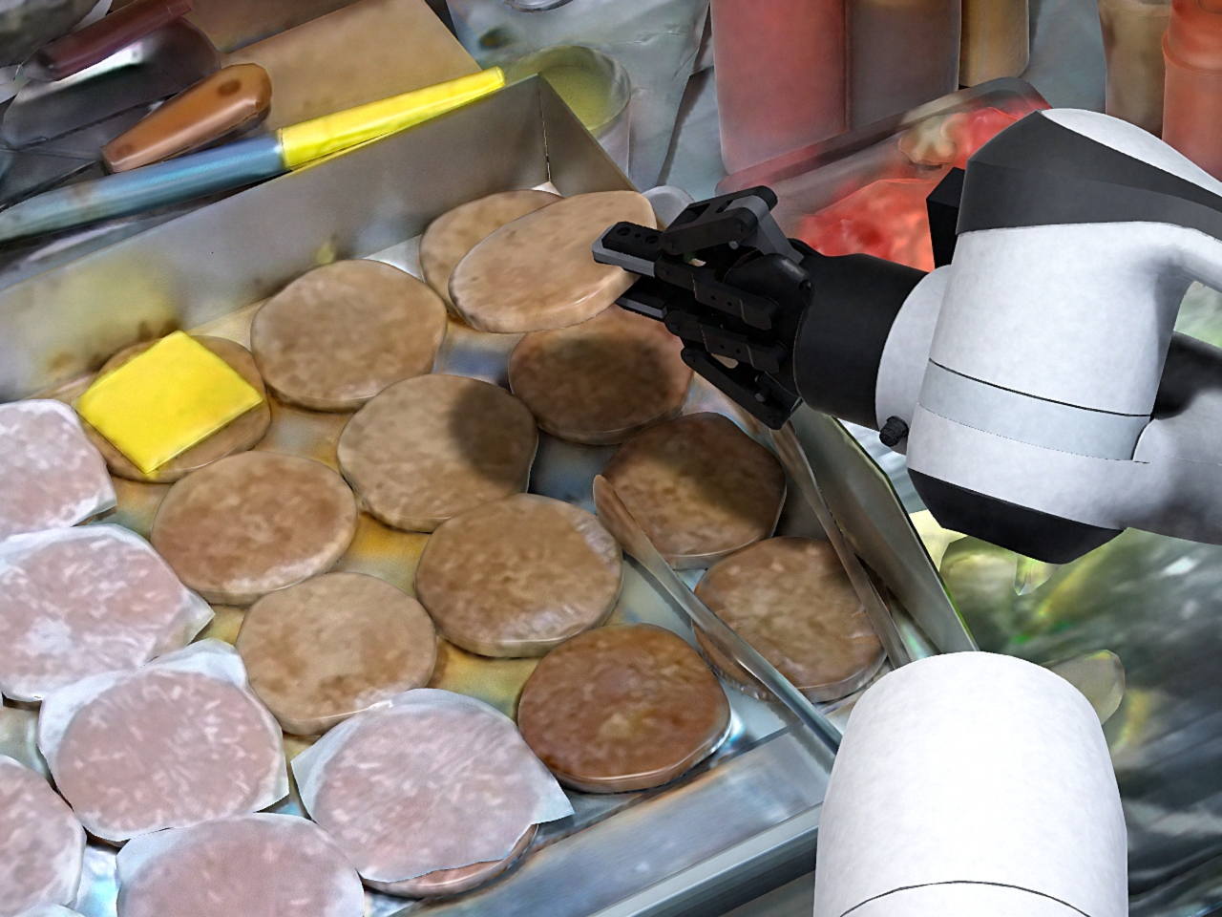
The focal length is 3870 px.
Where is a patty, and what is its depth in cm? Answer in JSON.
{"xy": [559, 278], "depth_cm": 181.2}
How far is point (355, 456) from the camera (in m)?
1.99
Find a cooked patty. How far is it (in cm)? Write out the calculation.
Location: (235, 551)
Edges: (166, 561), (347, 483)
Apparent span = sqrt((347 - 166)^2 + (561 - 483)^2) = 197 px
Actual span ≈ 10.1 cm
Distance from the camera = focal length * actual span / apparent span = 3870 * 10.1 / 197 = 198.4 cm
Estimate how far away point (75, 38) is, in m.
2.17
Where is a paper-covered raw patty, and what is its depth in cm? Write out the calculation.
Location: (415, 776)
Edges: (338, 846), (518, 728)
Apparent span = sqrt((518 - 338)^2 + (846 - 728)^2) = 215 px
Actual span ≈ 10.7 cm
Distance from the camera = focal length * actual span / apparent span = 3870 * 10.7 / 215 = 192.6 cm
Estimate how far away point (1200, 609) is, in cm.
208.4
